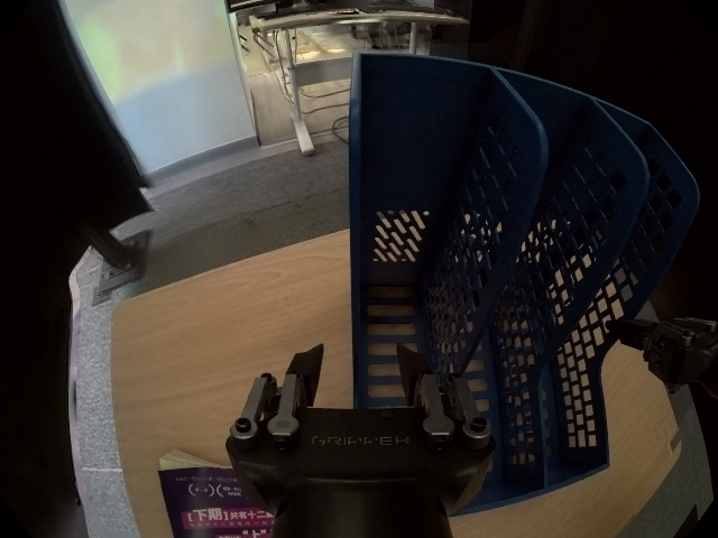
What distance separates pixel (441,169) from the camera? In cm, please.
20.8 cm.
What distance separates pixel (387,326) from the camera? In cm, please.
34.0 cm.
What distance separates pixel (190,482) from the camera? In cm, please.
21.3 cm.
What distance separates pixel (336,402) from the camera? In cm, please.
29.3 cm.
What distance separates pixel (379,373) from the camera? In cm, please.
31.0 cm.
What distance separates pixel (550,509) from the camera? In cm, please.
20.8 cm.
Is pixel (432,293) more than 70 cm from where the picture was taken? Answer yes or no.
No.
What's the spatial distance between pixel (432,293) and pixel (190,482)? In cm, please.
33.9 cm.
